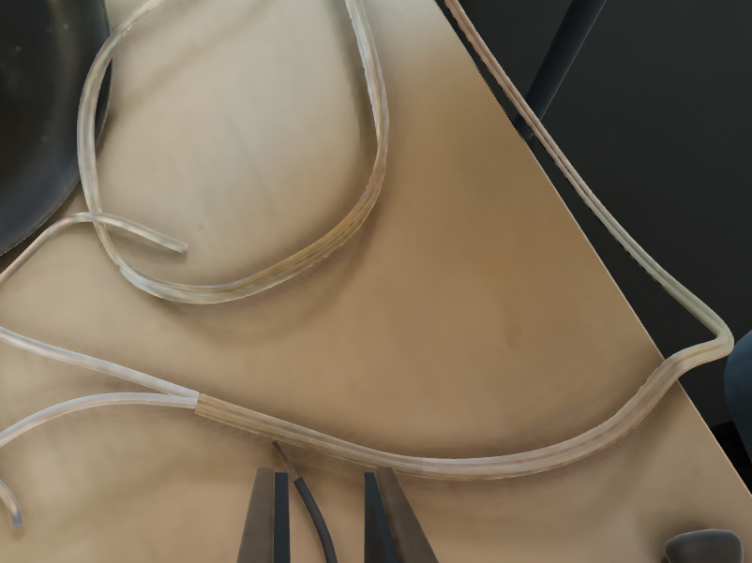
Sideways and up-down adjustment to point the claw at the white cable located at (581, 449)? About 2.7 inches right and 0.3 inches up.
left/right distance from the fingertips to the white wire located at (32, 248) Close to 3.5 inches left.
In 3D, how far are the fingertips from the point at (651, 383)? Estimated at 4.0 inches.
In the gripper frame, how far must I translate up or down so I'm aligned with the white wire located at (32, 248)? Should be 2.1 inches up.
